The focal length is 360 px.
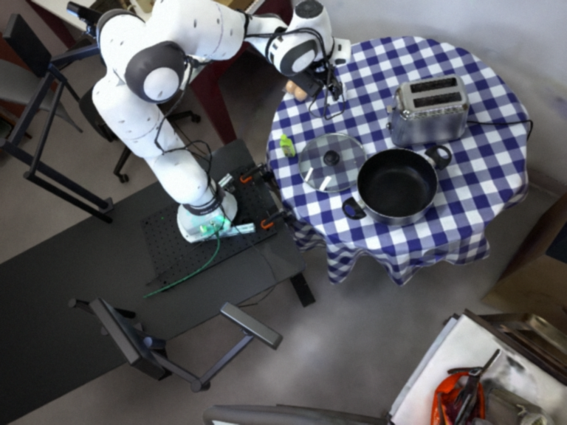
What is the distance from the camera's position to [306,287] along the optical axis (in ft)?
5.98

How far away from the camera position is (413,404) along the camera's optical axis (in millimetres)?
1133

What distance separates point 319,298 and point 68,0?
2185mm

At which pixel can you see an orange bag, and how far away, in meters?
(455, 401), 1.092 meters

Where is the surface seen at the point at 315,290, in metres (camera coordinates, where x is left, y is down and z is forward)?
(-0.169, 0.410, 1.911)

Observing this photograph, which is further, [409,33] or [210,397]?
[210,397]

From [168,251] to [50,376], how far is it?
57.5 cm

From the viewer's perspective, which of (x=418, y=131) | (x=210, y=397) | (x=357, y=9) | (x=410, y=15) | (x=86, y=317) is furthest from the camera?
(x=210, y=397)

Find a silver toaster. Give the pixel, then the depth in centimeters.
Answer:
(410, 116), 113.2 centimeters

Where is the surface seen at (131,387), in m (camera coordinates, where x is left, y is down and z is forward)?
(0.802, 0.923, 1.920)

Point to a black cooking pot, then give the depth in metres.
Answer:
(411,189), 1.226 metres

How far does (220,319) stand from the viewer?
1.96 metres

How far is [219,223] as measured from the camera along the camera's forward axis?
1.24 meters

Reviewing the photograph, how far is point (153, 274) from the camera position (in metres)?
1.31

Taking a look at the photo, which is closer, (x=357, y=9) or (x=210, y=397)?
(x=357, y=9)

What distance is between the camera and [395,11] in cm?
157.3

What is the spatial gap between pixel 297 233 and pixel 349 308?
2.043ft

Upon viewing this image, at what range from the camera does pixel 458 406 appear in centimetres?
109.4

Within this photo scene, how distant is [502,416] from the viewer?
3.319ft

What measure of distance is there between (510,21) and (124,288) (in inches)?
66.10

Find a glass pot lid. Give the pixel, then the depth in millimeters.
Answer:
(321,156), 1316 millimeters
